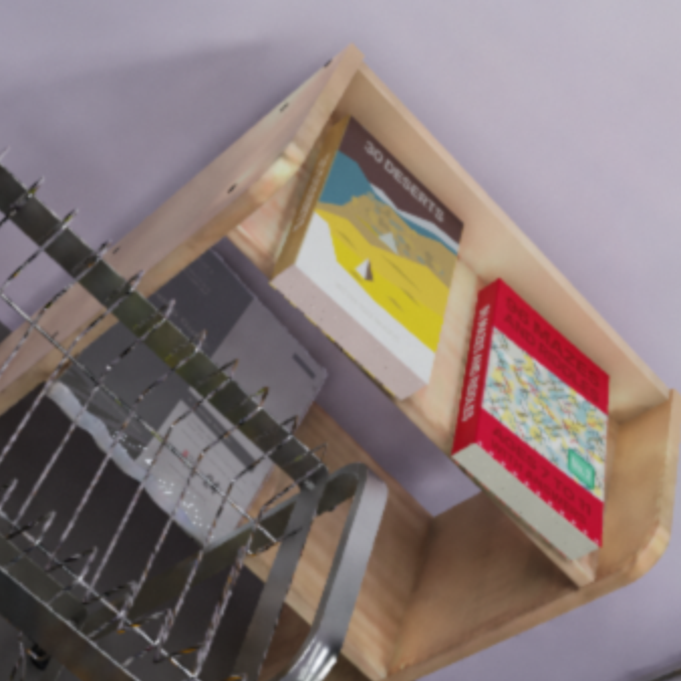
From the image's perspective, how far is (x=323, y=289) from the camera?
3.013ft

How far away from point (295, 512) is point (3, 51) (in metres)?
0.49

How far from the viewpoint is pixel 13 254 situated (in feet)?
4.26

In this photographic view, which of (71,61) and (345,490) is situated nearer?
(345,490)

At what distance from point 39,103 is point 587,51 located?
462 mm

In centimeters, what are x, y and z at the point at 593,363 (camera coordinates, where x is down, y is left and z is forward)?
(1.9, -20.4, 114.1)

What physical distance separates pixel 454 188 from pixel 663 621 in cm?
56.9

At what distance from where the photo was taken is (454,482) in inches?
53.57

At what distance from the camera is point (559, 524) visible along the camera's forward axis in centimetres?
99.8

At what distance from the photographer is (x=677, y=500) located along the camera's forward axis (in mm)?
1317

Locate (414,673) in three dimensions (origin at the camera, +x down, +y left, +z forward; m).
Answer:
(0.271, -0.059, 1.136)

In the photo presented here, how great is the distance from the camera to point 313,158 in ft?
3.41

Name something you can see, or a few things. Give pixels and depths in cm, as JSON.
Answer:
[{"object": "red book", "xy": [518, 448], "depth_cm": 99.8}, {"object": "yellow book", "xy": [389, 240], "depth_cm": 100.9}]

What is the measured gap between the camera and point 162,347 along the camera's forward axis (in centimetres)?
94.1

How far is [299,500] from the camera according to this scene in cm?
97.3

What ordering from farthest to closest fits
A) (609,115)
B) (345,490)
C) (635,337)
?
(635,337) → (609,115) → (345,490)

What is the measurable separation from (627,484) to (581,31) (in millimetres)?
348
